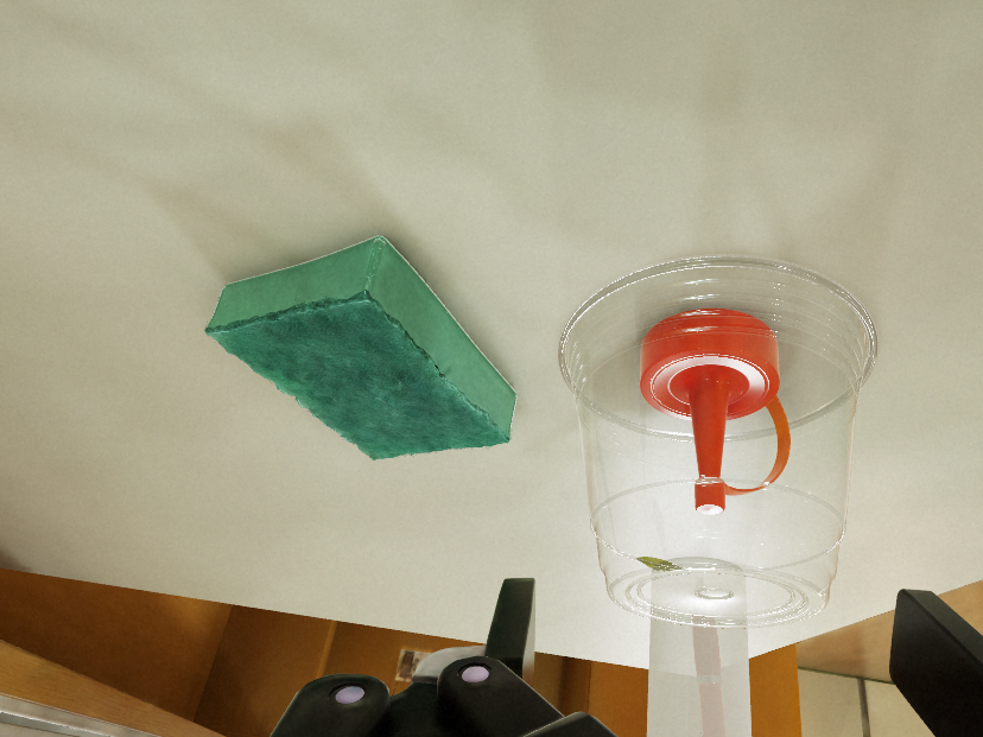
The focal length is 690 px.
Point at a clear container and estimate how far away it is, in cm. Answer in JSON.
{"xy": [668, 379], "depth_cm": 17.2}
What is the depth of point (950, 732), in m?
0.129
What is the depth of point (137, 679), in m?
1.518
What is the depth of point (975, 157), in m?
0.146
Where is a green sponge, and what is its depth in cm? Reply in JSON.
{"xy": [379, 377], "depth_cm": 20.6}
